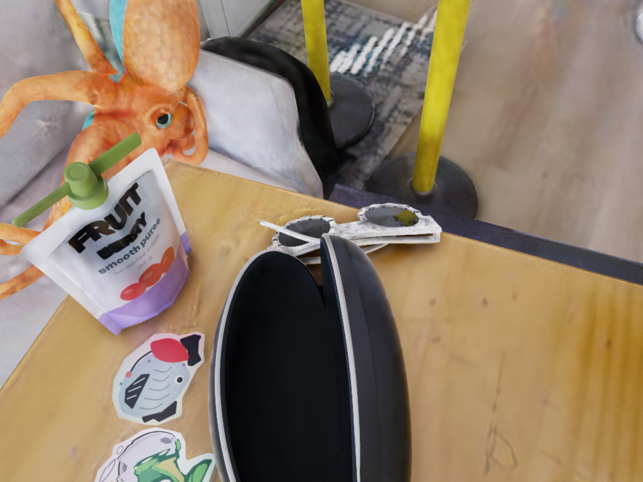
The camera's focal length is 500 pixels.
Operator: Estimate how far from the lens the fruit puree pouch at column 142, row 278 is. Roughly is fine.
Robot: 0.29 m
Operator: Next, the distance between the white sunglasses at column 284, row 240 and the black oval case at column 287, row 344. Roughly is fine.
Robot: 0.07 m
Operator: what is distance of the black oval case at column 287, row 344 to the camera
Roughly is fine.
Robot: 0.30 m
